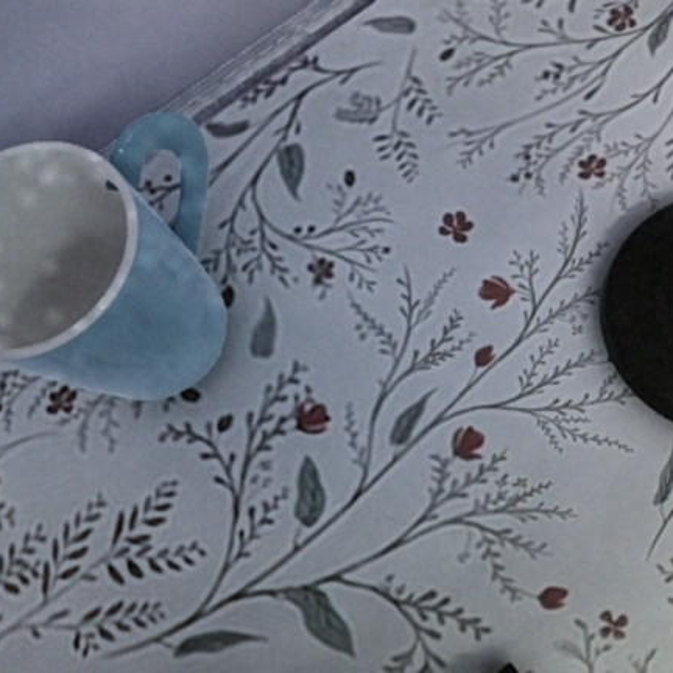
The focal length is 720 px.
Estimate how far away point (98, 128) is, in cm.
39.6
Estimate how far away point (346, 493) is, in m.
0.33
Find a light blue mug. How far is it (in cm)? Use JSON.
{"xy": [33, 236], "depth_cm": 30.3}
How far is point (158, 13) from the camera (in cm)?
36.4
